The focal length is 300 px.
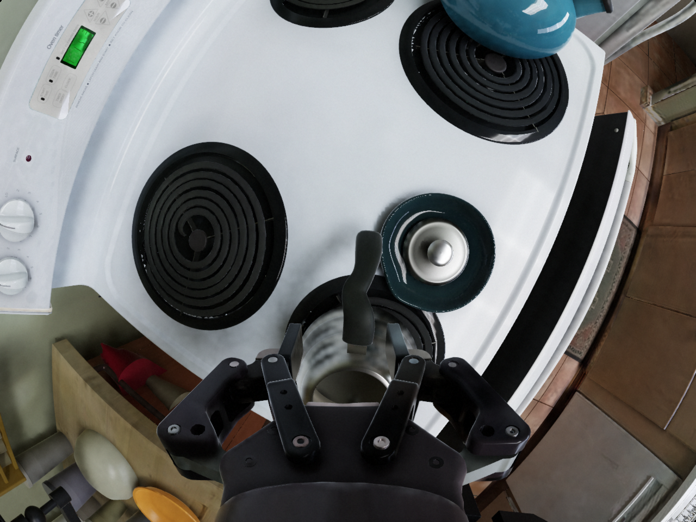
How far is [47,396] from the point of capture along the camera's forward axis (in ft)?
1.370

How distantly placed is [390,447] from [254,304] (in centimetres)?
29.4

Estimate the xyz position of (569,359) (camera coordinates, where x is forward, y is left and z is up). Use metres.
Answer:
(1.179, -1.131, -0.505)

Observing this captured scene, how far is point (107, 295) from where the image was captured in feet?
1.206

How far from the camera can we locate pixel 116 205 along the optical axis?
354mm

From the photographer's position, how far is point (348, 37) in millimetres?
314

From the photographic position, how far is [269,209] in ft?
1.141

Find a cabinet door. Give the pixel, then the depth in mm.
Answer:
(645, 352), 770 mm

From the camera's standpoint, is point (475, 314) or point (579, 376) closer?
point (475, 314)

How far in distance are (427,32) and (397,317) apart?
36.3 cm

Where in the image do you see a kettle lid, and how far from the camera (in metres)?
(435,250), 0.295 metres

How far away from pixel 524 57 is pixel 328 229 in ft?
1.105

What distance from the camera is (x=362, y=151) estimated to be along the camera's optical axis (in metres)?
0.326

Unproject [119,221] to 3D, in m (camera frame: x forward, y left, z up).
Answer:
(0.358, 0.346, 0.061)

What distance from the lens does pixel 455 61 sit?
11.79 inches

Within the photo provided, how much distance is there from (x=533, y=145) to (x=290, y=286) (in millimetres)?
349

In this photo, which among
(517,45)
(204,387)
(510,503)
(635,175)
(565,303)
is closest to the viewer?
(204,387)

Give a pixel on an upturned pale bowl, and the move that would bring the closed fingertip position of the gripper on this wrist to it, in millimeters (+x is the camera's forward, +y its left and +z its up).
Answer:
(105, 462), offset (181, 494, -365)

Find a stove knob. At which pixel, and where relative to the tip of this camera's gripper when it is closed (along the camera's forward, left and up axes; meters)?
(13, 215), offset (-0.012, 0.361, 0.097)

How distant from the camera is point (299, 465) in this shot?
0.260 feet

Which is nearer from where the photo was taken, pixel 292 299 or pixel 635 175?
pixel 292 299
